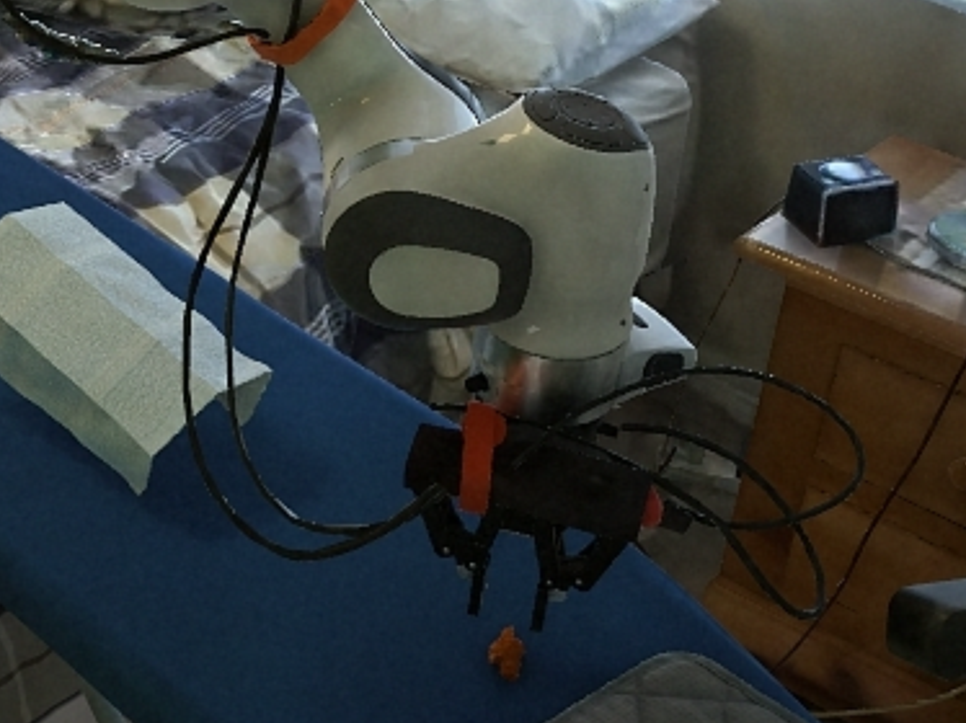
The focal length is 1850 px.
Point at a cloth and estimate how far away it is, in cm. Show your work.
Position in the image: (32, 282)
Opposite edges: (30, 399), (142, 268)
Size in the image = √((142 − 30)² + (399 − 268)²) = 172 px
Real size ≈ 12.8 cm
Distance = focal length × real size / size in the image = 1850 × 12.8 / 172 = 137.7 cm
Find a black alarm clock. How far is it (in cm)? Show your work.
Position in the image: (861, 210)
Opposite edges: (782, 209), (898, 194)
Size in the image = √((898 − 782)² + (209 − 194)²) = 117 px
Real size ≈ 12.9 cm
Distance = focal length × real size / size in the image = 1850 × 12.9 / 117 = 204.0 cm
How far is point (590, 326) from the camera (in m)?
1.008
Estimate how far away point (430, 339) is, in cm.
218.6
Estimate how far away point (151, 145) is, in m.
2.134
